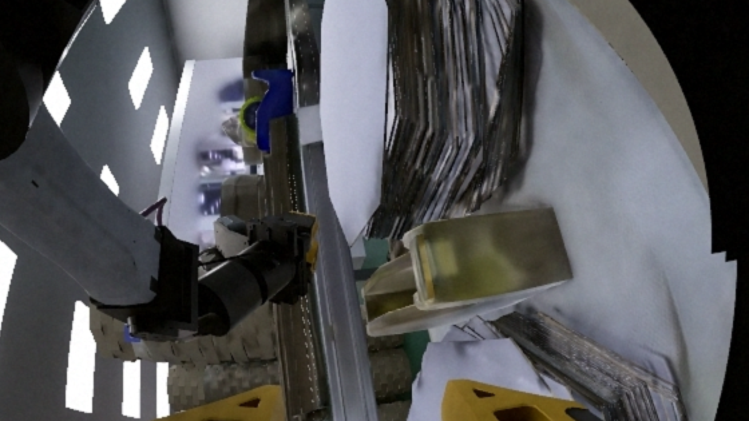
fingertip distance (the tape dispenser at x=451, y=273) - 15.6 centimeters
pixel x=423, y=279 depth along approach from the fingertips - 12.7 centimeters
pixel x=518, y=119 from gripper fingertips - 27.6 centimeters
sideways alignment to pixel x=99, y=281 - left by 16.1 centimeters
lateral move to align with pixel x=423, y=279 - right by 4.8 centimeters
